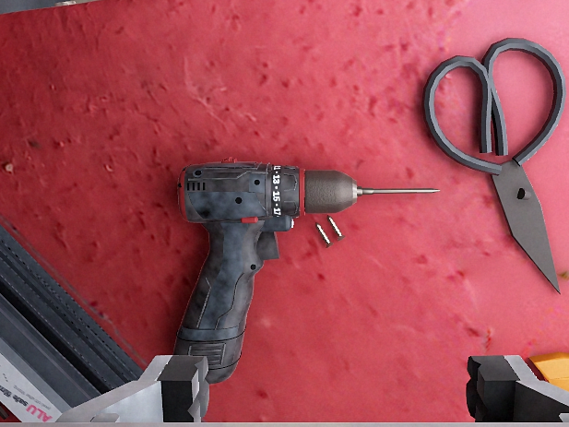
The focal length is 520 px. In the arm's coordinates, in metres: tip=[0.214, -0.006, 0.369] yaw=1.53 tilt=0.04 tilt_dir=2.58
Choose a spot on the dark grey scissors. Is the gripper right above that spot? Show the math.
Dark grey scissors: at (533, 243)
Spot straight below the gripper: (328, 210)
Error right in the image ≈ 0.178 m
Error up in the image ≈ -0.028 m
Image right, in the arm's axes = (cos(yaw), sin(yaw)) = (cos(1.53), sin(1.53)) = (0.041, 0.999)
Image up, in the arm's axes = (-sin(yaw), cos(yaw)) = (-0.999, 0.041)
Move = error right × image right + error up × image up = 0.178 × (0.041, 0.999) + (-0.028) × (-0.999, 0.041) = (0.035, 0.177) m
Goal = tip + move = (0.214, -0.006) + (0.035, 0.177) = (0.249, 0.171) m
Distance to move = √(0.035² + 0.177²) = 0.180 m
Lined up (within 0.02 m)? 0.180 ≥ 0.02, so no
